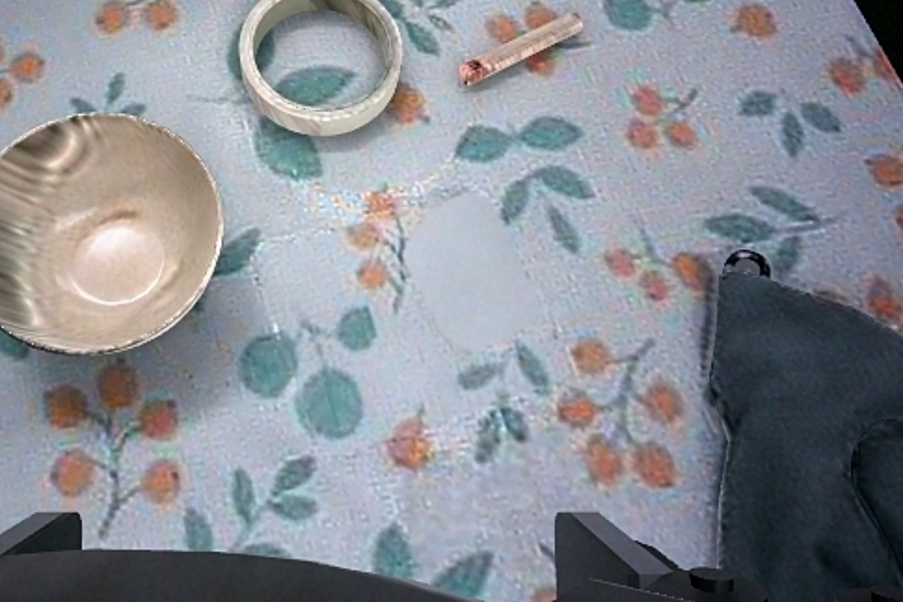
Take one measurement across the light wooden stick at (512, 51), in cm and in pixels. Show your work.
Physical size ≈ 8.5 cm
Opposite edges: (458, 78), (580, 19)
Apparent size = √((580 − 458)² + (78 − 19)²) = 136 px
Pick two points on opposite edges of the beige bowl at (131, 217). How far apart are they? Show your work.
Physical size ≈ 11.6 cm
Opposite edges: (91, 112), (91, 355)
Apparent size = 355 − 112 = 243 px
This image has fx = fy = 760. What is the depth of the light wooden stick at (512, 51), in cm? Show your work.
Distance from the camera = focal length × physical size / apparent size = 760 × 8.5 / 136 = 47.5 cm
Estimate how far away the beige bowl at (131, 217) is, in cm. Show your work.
Distance from the camera = focal length × physical size / apparent size = 760 × 11.6 / 243 = 36.3 cm
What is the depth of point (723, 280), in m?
0.409
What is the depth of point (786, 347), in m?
0.392
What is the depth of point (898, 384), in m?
0.387
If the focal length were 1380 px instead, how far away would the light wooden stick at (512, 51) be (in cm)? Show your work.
Distance from the camera = focal length × physical size / apparent size = 1380 × 8.5 / 136 = 86.2 cm
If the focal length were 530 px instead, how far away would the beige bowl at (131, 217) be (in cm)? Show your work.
Distance from the camera = focal length × physical size / apparent size = 530 × 11.6 / 243 = 25.3 cm
